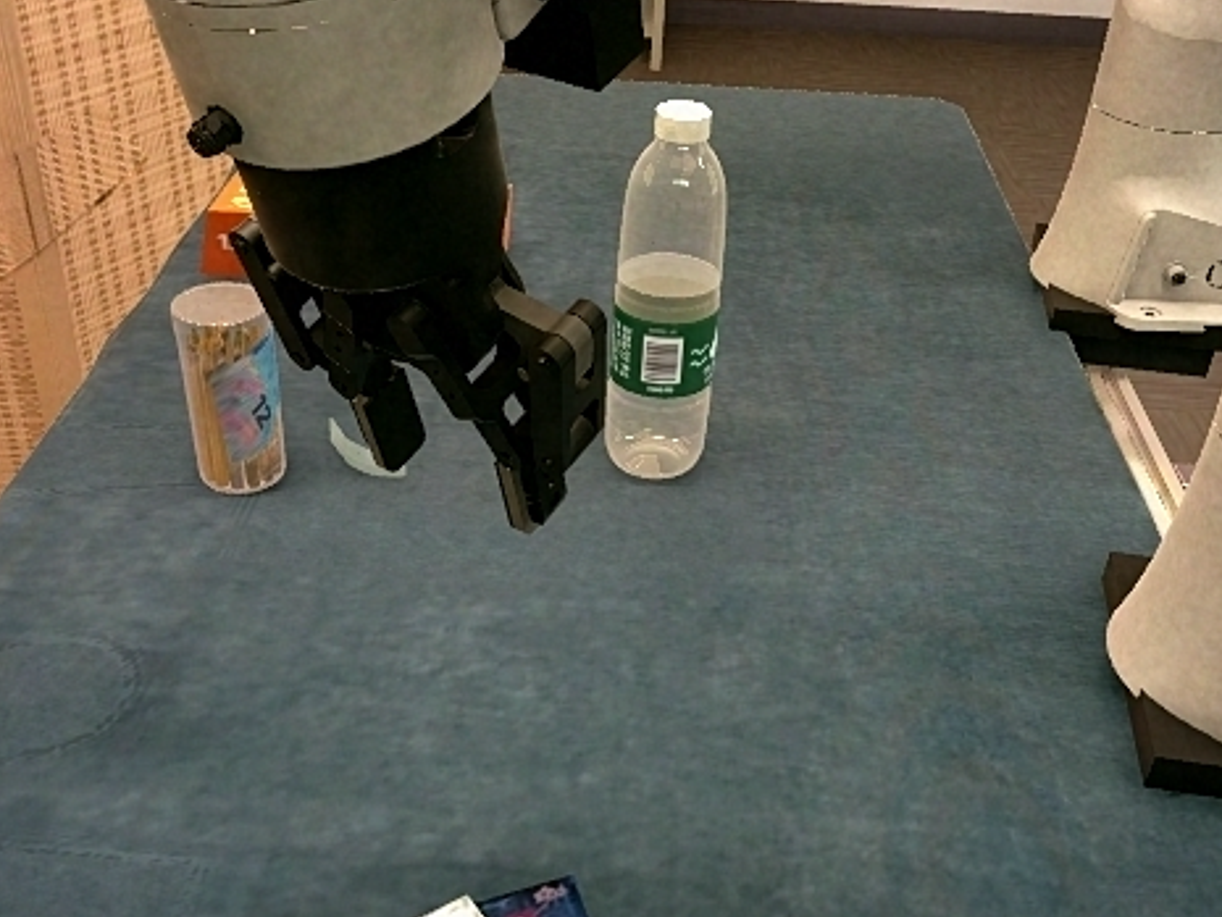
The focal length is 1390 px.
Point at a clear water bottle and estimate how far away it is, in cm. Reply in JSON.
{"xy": [679, 195], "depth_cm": 77.3}
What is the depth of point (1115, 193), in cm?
105.1
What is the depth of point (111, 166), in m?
1.720
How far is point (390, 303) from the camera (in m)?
0.433
